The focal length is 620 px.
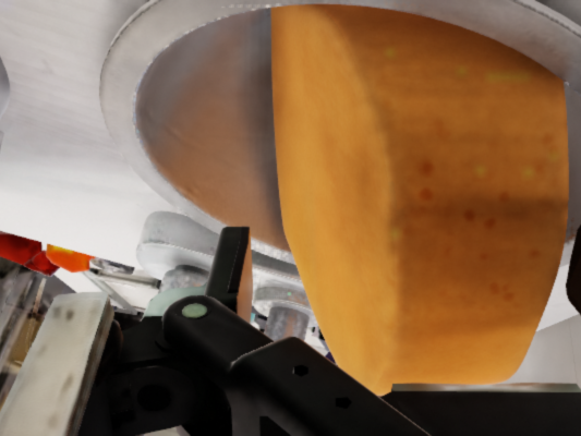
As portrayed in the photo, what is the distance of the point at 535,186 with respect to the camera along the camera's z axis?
0.444 feet

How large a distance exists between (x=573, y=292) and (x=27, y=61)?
173mm

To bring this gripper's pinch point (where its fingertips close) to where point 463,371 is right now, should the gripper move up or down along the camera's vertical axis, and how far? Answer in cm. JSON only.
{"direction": "down", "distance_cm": 3.5}

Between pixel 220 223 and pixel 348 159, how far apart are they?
101mm

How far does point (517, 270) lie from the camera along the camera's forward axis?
0.141 metres

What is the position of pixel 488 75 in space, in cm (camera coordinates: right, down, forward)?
(4.4, -3.1, 13.8)

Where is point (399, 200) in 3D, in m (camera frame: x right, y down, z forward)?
(0.024, -0.004, 0.135)

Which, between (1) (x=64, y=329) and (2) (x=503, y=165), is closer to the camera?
(1) (x=64, y=329)

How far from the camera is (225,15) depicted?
14.3 cm

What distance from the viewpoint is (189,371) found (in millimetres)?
113

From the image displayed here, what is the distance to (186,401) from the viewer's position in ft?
0.375

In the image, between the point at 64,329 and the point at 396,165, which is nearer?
the point at 64,329

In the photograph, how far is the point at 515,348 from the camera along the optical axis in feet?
0.517

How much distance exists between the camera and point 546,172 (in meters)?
0.135

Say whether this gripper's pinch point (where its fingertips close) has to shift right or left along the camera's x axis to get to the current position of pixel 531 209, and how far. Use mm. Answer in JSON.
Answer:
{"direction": "right", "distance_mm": 22}

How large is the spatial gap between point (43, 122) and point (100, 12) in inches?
3.05

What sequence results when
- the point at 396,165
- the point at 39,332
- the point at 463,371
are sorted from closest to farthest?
1. the point at 39,332
2. the point at 396,165
3. the point at 463,371

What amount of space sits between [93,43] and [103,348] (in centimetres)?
10.9

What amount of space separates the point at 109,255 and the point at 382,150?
10.03 inches

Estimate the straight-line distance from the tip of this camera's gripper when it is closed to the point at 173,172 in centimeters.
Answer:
9.6

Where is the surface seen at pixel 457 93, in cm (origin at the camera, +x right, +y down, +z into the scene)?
(3.6, -2.7, 13.6)

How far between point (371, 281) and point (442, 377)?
0.111 feet

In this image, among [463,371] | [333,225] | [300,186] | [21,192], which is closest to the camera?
[463,371]

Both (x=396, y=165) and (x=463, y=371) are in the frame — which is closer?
(x=396, y=165)

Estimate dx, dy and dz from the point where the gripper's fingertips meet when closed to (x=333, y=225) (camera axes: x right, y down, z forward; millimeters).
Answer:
(-18, -3, 14)

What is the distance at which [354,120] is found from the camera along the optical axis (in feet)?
0.480

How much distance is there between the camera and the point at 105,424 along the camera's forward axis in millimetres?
105
